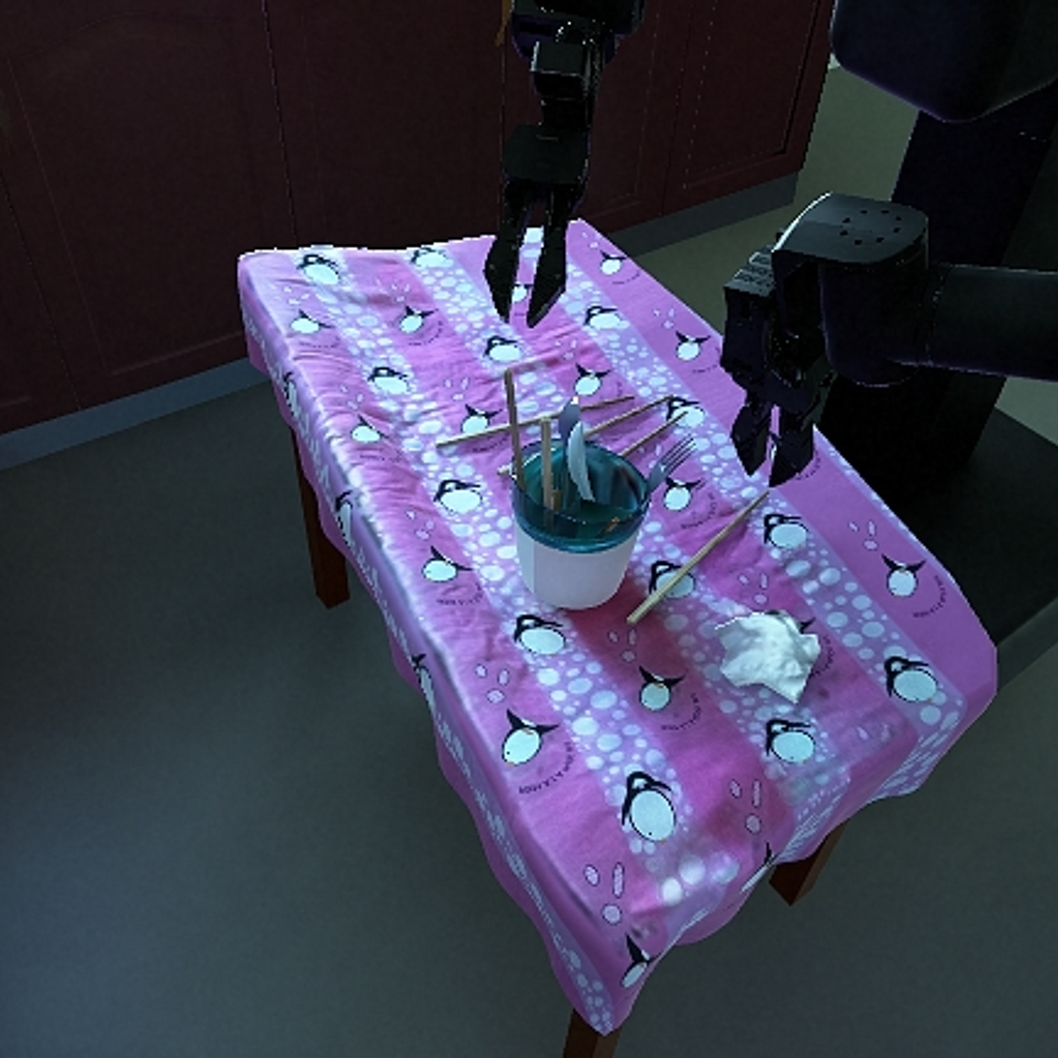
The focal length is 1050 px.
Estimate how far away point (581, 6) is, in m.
1.041
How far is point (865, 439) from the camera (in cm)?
138.3
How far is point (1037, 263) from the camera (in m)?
1.198
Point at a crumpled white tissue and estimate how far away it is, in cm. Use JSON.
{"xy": [757, 635], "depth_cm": 95.8}
